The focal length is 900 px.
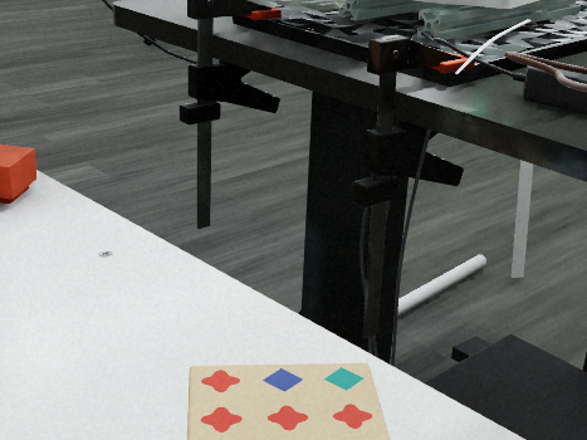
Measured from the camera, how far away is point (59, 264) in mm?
462

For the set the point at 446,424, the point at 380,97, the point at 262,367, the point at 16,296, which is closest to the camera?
the point at 262,367

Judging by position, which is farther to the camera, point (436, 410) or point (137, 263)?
point (137, 263)

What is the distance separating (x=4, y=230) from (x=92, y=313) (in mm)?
103

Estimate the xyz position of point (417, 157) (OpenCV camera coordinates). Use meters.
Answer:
(0.105, -0.052, 0.754)

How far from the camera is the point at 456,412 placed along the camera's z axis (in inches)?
14.24

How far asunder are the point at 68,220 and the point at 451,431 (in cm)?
25.8

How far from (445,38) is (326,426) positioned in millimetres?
638

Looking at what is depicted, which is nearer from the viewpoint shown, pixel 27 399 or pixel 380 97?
pixel 27 399

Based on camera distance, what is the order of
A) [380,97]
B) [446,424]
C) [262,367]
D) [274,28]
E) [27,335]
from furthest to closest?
[274,28] → [380,97] → [27,335] → [446,424] → [262,367]

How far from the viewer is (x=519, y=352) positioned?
5.233 ft

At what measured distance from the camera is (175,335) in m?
0.406

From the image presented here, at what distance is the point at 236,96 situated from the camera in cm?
92.4

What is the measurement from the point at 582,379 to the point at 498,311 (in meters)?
0.596

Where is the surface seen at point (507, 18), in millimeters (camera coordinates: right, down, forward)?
(218, -206, 911)

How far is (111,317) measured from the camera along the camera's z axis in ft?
1.370

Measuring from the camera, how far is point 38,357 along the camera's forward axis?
386 millimetres

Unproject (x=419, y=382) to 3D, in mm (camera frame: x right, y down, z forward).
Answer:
(54, 69, 380)

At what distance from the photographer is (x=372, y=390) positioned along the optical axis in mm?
275

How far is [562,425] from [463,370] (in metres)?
0.201

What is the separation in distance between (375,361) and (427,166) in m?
0.395

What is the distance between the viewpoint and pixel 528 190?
7.035 ft

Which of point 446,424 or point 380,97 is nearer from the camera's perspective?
point 446,424
